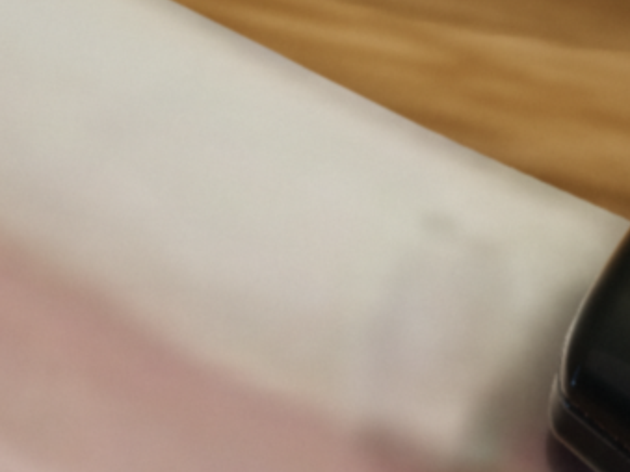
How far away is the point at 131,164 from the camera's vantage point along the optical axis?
0.662 feet

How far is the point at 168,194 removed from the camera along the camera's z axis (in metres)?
0.199

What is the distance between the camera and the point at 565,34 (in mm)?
217

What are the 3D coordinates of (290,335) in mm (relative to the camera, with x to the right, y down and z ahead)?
(-2, 8, 189)

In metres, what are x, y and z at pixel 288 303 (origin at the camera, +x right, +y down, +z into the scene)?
(-0.002, 0.006, 0.191)

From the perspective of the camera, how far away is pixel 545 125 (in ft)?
0.693

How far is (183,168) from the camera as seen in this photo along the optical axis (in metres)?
0.201

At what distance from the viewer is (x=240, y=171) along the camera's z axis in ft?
0.657

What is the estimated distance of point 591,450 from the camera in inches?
6.82

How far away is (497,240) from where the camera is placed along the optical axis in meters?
0.195

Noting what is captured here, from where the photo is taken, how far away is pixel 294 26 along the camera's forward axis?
0.708 feet
